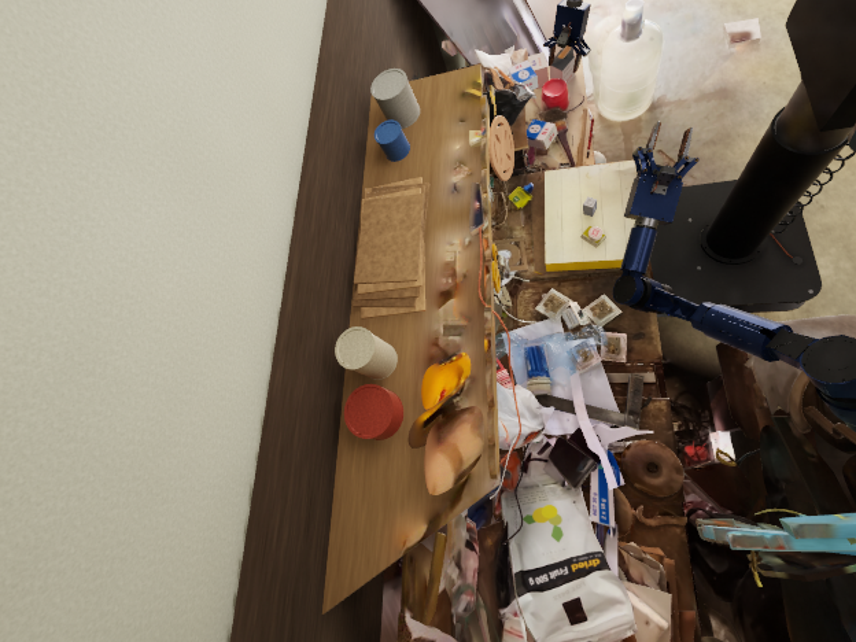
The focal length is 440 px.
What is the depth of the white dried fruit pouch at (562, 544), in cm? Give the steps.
Physical size ≈ 19.1 cm
Edges: (511, 567), (593, 531)
Apparent size = √((593 - 511)² + (567 - 531)²) = 90 px
Depth = focal length × physical size / apparent size = 440 × 19.1 / 90 = 93.4 cm
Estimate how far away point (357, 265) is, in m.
1.00
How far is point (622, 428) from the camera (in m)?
1.02
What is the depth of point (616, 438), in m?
1.02
